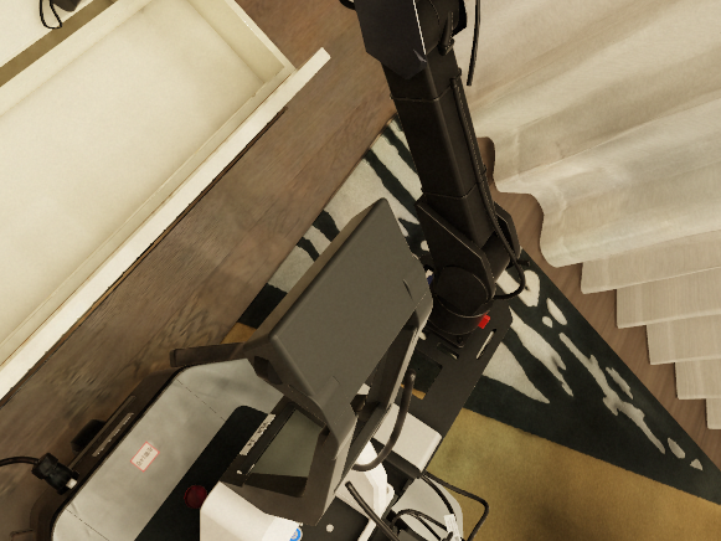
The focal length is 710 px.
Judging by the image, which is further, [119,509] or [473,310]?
[119,509]

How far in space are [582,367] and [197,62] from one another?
1210mm

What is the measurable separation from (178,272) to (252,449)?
0.722m

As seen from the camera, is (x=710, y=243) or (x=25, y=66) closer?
(x=25, y=66)

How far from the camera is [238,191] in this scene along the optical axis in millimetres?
1313

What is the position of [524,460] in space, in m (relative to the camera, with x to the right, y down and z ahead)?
(0.366, 0.425, 1.576)

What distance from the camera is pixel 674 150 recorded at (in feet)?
4.646

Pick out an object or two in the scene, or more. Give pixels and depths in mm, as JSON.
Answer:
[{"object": "cabinet drawer", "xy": [73, 183], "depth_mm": 845}]

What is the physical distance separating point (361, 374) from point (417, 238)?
3.945ft

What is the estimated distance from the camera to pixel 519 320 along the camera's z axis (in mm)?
1642

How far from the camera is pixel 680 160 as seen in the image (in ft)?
4.671

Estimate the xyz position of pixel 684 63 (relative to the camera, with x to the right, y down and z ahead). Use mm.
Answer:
(600, -383, 1272)

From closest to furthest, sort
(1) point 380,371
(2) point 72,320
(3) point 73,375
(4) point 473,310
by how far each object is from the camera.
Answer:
(1) point 380,371
(2) point 72,320
(4) point 473,310
(3) point 73,375

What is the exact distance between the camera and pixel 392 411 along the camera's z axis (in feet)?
2.722

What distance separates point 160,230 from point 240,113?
0.712ft

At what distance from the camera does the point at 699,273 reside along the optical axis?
164.4 cm

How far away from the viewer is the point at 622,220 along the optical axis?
152.8 centimetres

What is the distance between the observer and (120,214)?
86.8cm
